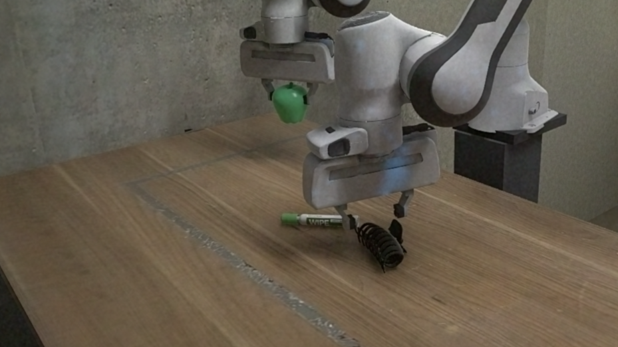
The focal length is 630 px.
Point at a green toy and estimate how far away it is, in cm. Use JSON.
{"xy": [285, 98], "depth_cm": 118.5}
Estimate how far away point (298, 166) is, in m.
1.24
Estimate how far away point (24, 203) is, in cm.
111.8
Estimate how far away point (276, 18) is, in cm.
112.4
